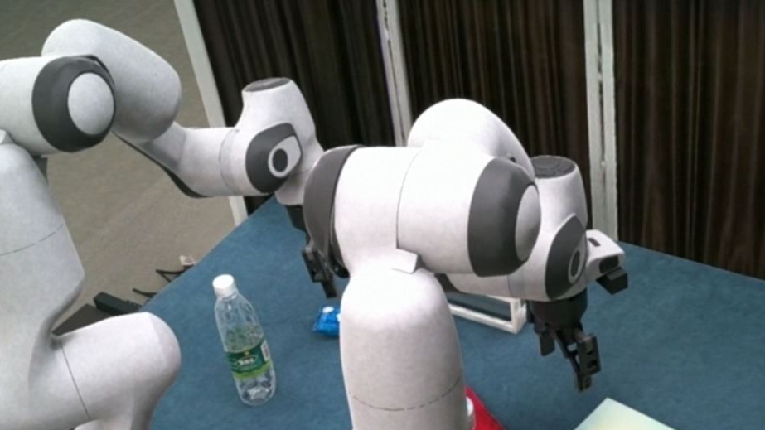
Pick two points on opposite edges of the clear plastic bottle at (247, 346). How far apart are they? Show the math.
True size ~ 6.3 cm
Opposite edges: (225, 354), (265, 340)
Size in pixels = sqrt((265 - 225)**2 + (354 - 340)**2) = 42 px
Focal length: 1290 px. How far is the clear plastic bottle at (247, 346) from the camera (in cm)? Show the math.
Distance from the camera = focal length * true size / size in pixels = 1290 * 6.3 / 42 = 193.5 cm
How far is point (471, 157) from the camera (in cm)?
113.9
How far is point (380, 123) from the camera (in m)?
2.69
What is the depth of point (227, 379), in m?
2.03
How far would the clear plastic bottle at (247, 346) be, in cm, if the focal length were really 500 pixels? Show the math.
Distance from the camera = focal length * true size / size in pixels = 500 * 6.3 / 42 = 75.0 cm
